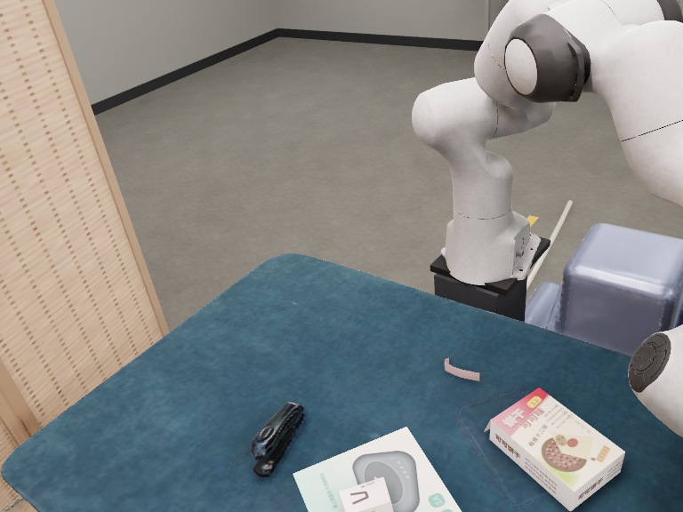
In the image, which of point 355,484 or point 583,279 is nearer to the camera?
point 355,484

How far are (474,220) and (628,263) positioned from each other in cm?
30.9

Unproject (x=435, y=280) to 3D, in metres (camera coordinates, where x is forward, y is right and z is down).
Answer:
(1.271, 0.193, 0.050)

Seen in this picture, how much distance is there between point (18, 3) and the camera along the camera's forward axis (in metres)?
1.243

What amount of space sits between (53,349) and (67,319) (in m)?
0.075

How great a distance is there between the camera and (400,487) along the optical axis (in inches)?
30.07

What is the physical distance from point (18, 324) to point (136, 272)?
36.3 cm

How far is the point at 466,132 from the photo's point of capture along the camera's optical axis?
103.5 centimetres

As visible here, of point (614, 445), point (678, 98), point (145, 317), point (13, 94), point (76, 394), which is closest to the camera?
point (678, 98)

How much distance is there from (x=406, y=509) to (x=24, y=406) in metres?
1.026

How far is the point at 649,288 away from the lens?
111.9 centimetres

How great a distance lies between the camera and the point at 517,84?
750 mm

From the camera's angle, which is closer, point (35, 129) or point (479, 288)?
point (479, 288)

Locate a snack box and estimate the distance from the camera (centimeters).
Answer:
[539,443], 84.2 centimeters

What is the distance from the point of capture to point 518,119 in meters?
1.034

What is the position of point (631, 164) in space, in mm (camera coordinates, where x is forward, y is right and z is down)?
(697, 327, -103)

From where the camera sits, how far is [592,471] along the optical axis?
79.7cm

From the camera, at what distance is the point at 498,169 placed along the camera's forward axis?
1100 mm

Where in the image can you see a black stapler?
(276,436)
